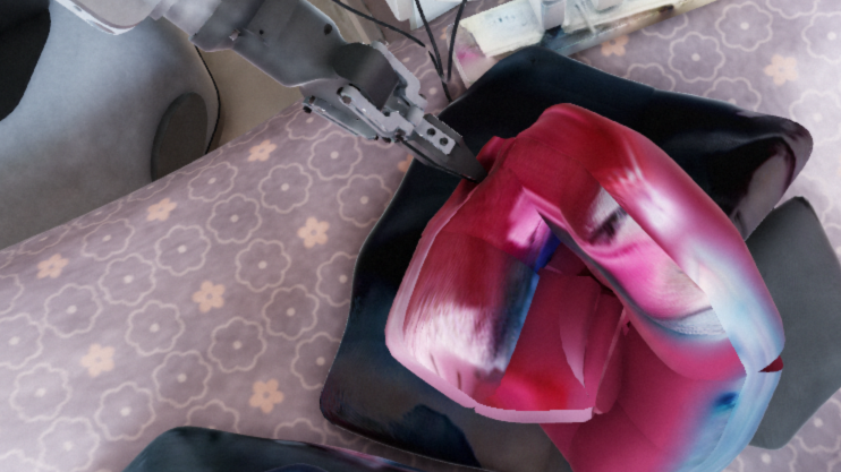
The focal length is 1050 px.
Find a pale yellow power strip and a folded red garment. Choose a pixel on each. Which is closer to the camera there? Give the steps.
Pale yellow power strip: pixel (497, 34), depth ≈ 86.5 cm
Folded red garment: pixel (613, 337), depth ≈ 63.2 cm
Compare the depths: 63.2 < 86.5
Closer to the camera: folded red garment
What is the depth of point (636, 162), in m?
0.570
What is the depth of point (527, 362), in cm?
62.2
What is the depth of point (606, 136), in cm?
60.2
